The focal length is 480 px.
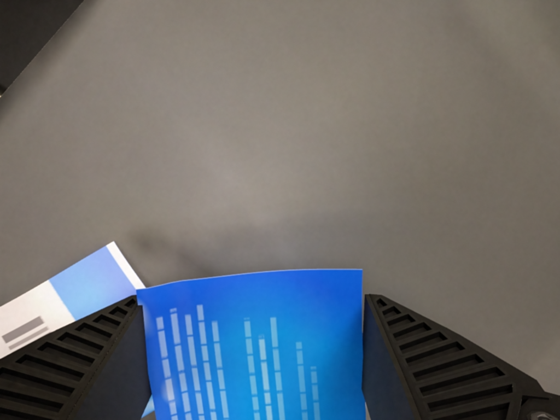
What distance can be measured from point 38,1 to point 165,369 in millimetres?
516

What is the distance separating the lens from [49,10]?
510 millimetres

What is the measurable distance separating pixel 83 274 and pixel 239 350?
65mm

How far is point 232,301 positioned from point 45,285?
0.075 meters

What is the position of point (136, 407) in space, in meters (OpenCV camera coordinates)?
(-0.034, 0.047, 0.115)

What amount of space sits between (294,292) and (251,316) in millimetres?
13

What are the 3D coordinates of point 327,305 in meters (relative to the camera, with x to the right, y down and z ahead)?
(0.012, 0.024, 0.123)

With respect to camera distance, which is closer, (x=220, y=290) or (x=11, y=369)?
(x=11, y=369)

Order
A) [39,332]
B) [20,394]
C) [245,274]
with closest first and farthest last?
[20,394] < [245,274] < [39,332]

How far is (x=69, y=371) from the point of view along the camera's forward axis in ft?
0.308

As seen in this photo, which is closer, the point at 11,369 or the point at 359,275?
the point at 11,369

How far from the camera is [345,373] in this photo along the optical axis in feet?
0.421

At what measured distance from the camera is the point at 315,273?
120 mm

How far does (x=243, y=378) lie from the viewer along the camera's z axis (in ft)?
0.418

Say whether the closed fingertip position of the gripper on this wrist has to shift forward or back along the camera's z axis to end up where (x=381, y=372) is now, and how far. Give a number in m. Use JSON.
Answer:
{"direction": "back", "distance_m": 0.027}

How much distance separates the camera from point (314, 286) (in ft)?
0.397

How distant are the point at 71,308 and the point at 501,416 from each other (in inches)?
5.18

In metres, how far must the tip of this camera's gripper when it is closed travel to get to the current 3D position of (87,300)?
0.064

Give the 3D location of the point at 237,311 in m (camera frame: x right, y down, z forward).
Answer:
(-0.011, 0.026, 0.123)

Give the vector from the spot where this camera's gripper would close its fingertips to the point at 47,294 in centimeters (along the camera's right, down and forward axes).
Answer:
(-7.0, -0.6, 2.6)

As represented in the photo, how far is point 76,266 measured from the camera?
158mm

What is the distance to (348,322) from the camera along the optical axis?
0.124 metres

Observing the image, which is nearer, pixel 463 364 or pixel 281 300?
pixel 463 364

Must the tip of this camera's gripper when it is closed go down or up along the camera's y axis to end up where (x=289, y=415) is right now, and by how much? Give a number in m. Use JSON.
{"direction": "down", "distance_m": 0.022}

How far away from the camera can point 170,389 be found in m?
0.127

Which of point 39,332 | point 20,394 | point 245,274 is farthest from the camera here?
point 39,332

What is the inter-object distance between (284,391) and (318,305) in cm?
2.6
